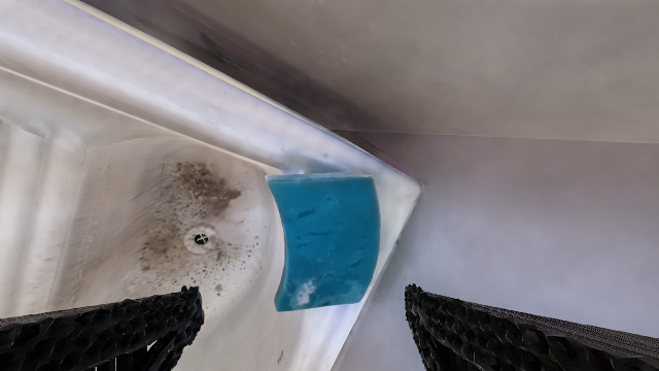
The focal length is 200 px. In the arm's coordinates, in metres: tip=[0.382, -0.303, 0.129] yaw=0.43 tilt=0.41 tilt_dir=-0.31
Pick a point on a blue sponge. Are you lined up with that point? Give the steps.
Blue sponge: pixel (345, 211)
Where the gripper would land: (290, 241)
Offset right in the picture ≈ 0.041 m
Offset up in the picture ≈ 0.019 m
Picture right, in the arm's axes = (cos(yaw), sin(yaw)) = (cos(0.43), sin(0.43)) = (0.909, 0.417)
Picture up, in the arm's axes = (-sin(yaw), cos(yaw)) = (-0.417, 0.909)
Move = offset right × picture right + offset up × picture up = 0.041 × (0.909, 0.417) + 0.019 × (-0.417, 0.909) = (0.029, 0.034) m
Goal = tip + move = (0.382, -0.303) + (0.029, 0.034) = (0.411, -0.269) m
Length of the move = √(0.029² + 0.034²) = 0.045 m
Lined up (within 0.02 m)? 0.045 ≥ 0.02, so no
